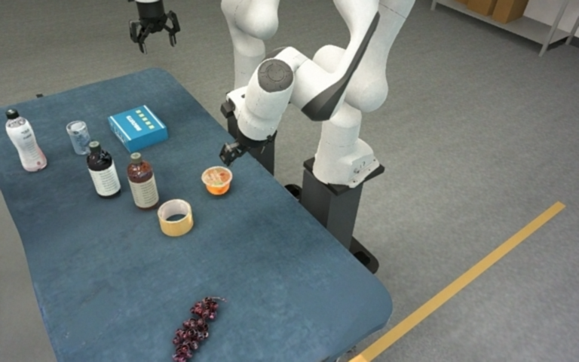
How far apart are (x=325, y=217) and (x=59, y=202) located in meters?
0.799

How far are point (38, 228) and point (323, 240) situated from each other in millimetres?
777

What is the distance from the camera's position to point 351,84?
1.085 m

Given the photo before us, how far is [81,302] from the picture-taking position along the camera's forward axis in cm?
101.8

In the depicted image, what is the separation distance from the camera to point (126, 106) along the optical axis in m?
1.628

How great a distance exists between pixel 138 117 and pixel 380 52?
0.862 m

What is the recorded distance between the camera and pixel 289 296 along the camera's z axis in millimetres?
1054

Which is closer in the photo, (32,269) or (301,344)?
(301,344)

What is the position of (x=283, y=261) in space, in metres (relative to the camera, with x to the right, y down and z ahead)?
(-0.017, 0.210, 1.132)

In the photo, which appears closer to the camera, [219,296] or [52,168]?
[219,296]

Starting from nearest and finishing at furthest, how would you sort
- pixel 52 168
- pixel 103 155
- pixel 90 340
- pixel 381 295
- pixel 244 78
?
pixel 90 340 → pixel 381 295 → pixel 103 155 → pixel 52 168 → pixel 244 78

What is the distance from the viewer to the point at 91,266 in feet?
3.590

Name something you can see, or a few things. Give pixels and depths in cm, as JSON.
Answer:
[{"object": "pink drink bottle", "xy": [30, 149], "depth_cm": 129.6}, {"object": "dark brown bottle", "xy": [101, 169], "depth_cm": 119.1}, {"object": "cylindrical container", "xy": [80, 143], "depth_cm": 138.1}, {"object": "yellow tape roll", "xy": [167, 207], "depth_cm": 120.5}, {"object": "reddish brown bottle", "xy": [145, 179], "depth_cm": 116.5}, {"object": "orange cup", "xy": [220, 184], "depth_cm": 125.7}]

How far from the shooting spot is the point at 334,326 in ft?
3.287

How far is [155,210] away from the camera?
1.247 meters

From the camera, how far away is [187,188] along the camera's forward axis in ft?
4.326

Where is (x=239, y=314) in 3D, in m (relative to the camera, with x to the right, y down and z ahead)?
(-0.117, 0.313, 1.013)

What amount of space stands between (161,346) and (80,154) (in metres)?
0.758
